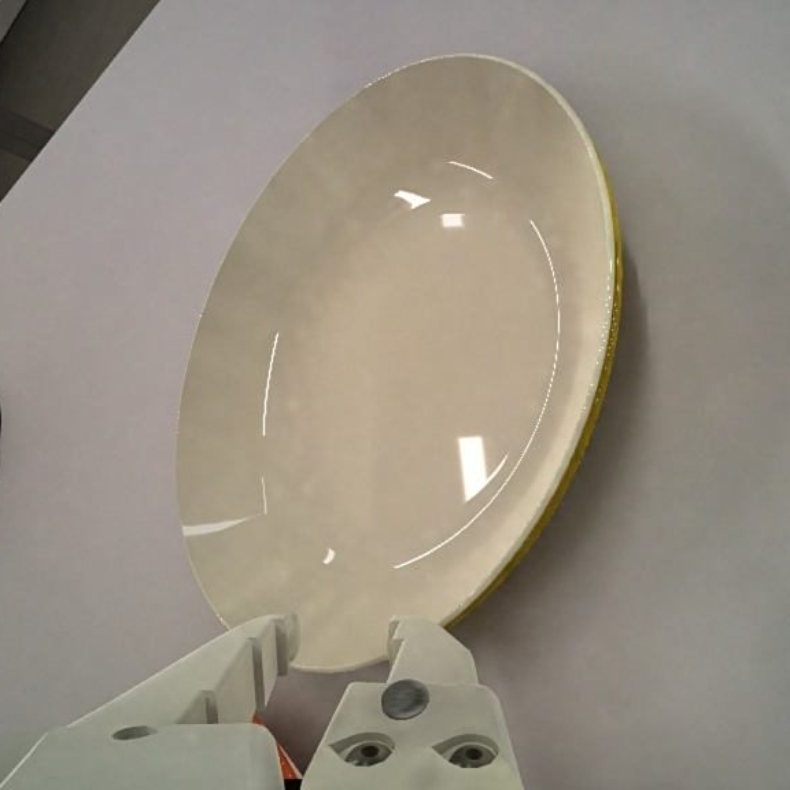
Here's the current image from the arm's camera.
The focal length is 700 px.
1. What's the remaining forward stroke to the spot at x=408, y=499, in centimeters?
Approximately 8.7 centimeters
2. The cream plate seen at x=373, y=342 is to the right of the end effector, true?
Nope
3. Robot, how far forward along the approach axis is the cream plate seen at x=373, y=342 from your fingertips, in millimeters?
Approximately 127 millimeters
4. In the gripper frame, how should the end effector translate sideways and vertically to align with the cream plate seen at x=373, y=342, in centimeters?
Left by 1.3 centimeters; up by 5.2 centimeters
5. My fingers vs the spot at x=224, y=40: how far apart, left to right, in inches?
Left by 4.9 inches
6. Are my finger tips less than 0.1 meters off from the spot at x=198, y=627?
Nope
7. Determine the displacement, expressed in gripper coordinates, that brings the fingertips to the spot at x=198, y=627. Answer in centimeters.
Left by 9.4 centimeters; down by 7.4 centimeters; forward by 15.4 centimeters
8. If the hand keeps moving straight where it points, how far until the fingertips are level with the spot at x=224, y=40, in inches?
Approximately 13.1 inches
